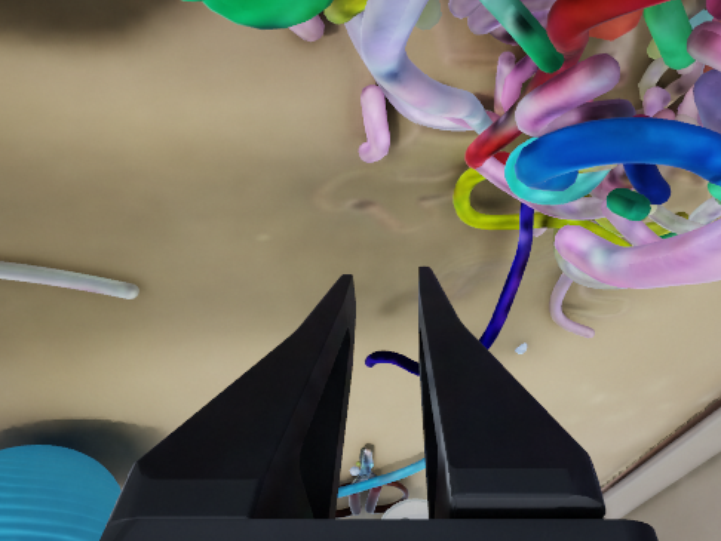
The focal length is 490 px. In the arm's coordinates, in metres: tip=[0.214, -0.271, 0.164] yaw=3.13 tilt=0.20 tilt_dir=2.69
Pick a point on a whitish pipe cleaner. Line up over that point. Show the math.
Whitish pipe cleaner: pixel (36, 276)
Going straight down, the gripper lands at: (362, 157)
Gap right in the image ~ -0.130 m
Gap up in the image ~ -0.036 m
Image right, in the arm's axes = (cos(yaw), sin(yaw)) = (cos(3.13), sin(3.13)) = (-1.000, 0.012)
Image up, in the arm's axes = (-sin(yaw), cos(yaw)) = (-0.012, -1.000)
Move = gap right * image right + gap up * image up = -0.130 * (-1.000, 0.012) + (-0.036) * (-0.012, -1.000) = (0.130, 0.034) m
Goal = tip + move = (0.214, -0.271) + (0.130, 0.034) = (0.344, -0.237) m
Length of the move = sqrt(0.130**2 + 0.034**2) = 0.134 m
Lined up before the move (within 0.02 m)? 0.134 >= 0.02, so no
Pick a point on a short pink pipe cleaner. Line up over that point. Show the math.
Short pink pipe cleaner: pixel (376, 120)
Going straight down, the gripper lands at: (362, 157)
Gap right in the image ~ 0.005 m
Gap up in the image ~ 0.022 m
Image right, in the arm's axes = (cos(yaw), sin(yaw)) = (cos(3.13), sin(3.13)) = (-1.000, 0.012)
Image up, in the arm's axes = (-sin(yaw), cos(yaw)) = (-0.012, -1.000)
Move = gap right * image right + gap up * image up = 0.005 * (-1.000, 0.012) + 0.022 * (-0.012, -1.000) = (-0.005, -0.022) m
Goal = tip + move = (0.214, -0.271) + (-0.005, -0.022) = (0.209, -0.293) m
Length of the move = sqrt((-0.005)**2 + (-0.022)**2) = 0.023 m
Lined up before the move (within 0.02 m)? 0.023 >= 0.02, so no
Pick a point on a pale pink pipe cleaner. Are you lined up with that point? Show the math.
Pale pink pipe cleaner: pixel (558, 289)
Going straight down, the gripper lands at: (362, 157)
Gap right in the image ~ 0.091 m
Gap up in the image ~ -0.083 m
Image right, in the arm's axes = (cos(yaw), sin(yaw)) = (cos(3.13), sin(3.13)) = (-1.000, 0.012)
Image up, in the arm's axes = (-sin(yaw), cos(yaw)) = (-0.012, -1.000)
Move = gap right * image right + gap up * image up = 0.091 * (-1.000, 0.012) + (-0.083) * (-0.012, -1.000) = (-0.090, 0.084) m
Goal = tip + move = (0.214, -0.271) + (-0.090, 0.084) = (0.124, -0.187) m
Length of the move = sqrt((-0.090)**2 + 0.084**2) = 0.123 m
Lined up (within 0.02 m)? 0.123 >= 0.02, so no
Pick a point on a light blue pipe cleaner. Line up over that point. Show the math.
Light blue pipe cleaner: pixel (389, 476)
Going straight down, the gripper lands at: (362, 157)
Gap right in the image ~ -0.002 m
Gap up in the image ~ -0.282 m
Image right, in the arm's axes = (cos(yaw), sin(yaw)) = (cos(3.13), sin(3.13)) = (-1.000, 0.012)
Image up, in the arm's axes = (-sin(yaw), cos(yaw)) = (-0.012, -1.000)
Move = gap right * image right + gap up * image up = -0.002 * (-1.000, 0.012) + (-0.282) * (-0.012, -1.000) = (0.005, 0.282) m
Goal = tip + move = (0.214, -0.271) + (0.005, 0.282) = (0.219, 0.011) m
Length of the move = sqrt(0.005**2 + 0.282**2) = 0.282 m
Lined up before the move (within 0.02 m)? 0.282 >= 0.02, so no
